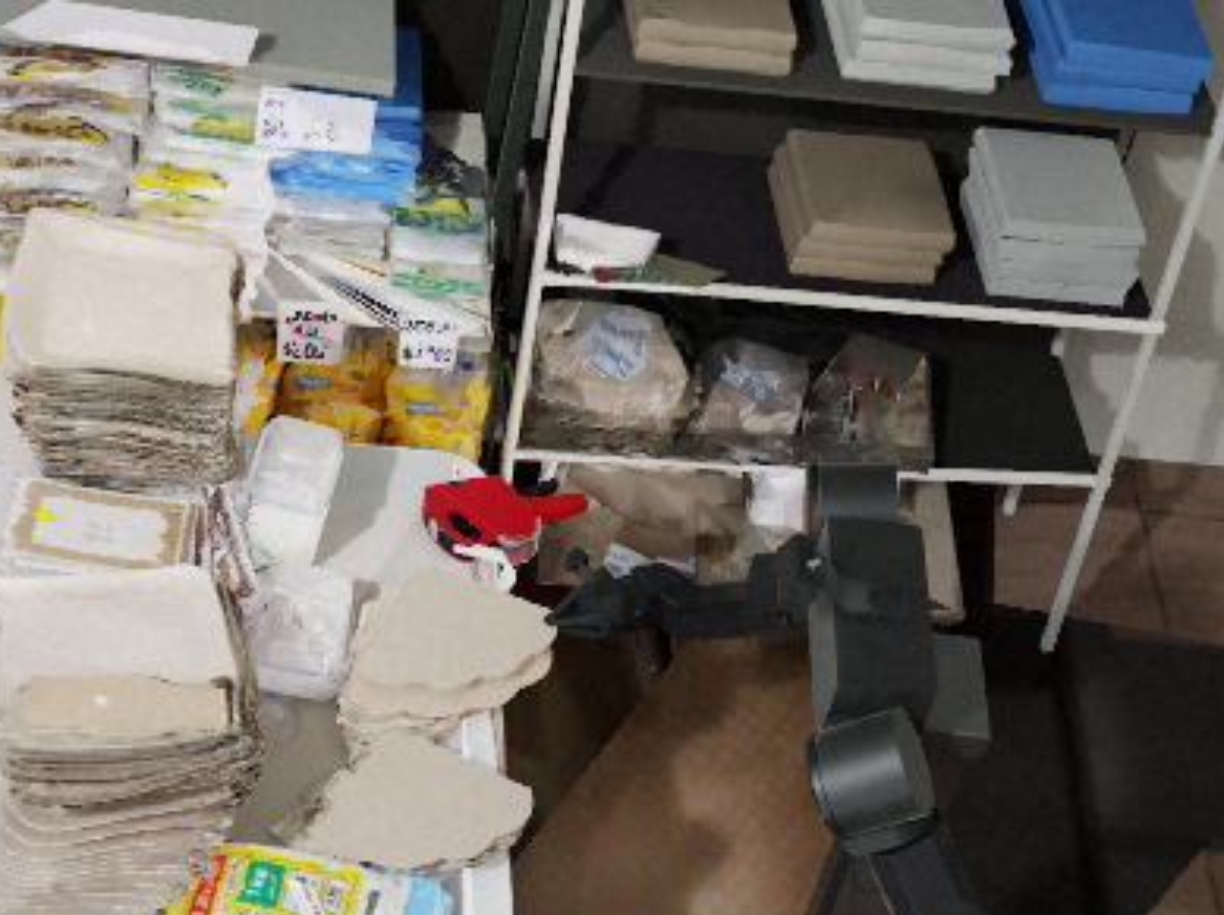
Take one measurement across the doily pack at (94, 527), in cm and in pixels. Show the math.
Physical size ≈ 21.1 cm
Opposite edges: (10, 516), (179, 539)
Size in pixels = √((179 - 10)² + (539 - 516)²) = 171 px
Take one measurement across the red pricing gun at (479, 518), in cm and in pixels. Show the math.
Physical size ≈ 22.1 cm
Opposite edges: (421, 518), (571, 518)
Size in pixels = 571 - 421 = 150 px
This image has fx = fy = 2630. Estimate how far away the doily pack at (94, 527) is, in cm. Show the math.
Depth = focal length × physical size / size in pixels = 2630 × 21.1 / 171 = 324.5 cm
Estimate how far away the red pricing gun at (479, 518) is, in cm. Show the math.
Depth = focal length × physical size / size in pixels = 2630 × 22.1 / 150 = 387.5 cm
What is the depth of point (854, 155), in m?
4.360
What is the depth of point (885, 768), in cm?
277.8
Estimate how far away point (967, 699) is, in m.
3.025
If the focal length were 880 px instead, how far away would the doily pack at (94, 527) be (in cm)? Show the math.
Depth = focal length × physical size / size in pixels = 880 × 21.1 / 171 = 108.6 cm
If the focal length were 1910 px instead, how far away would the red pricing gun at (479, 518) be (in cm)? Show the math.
Depth = focal length × physical size / size in pixels = 1910 × 22.1 / 150 = 281.4 cm
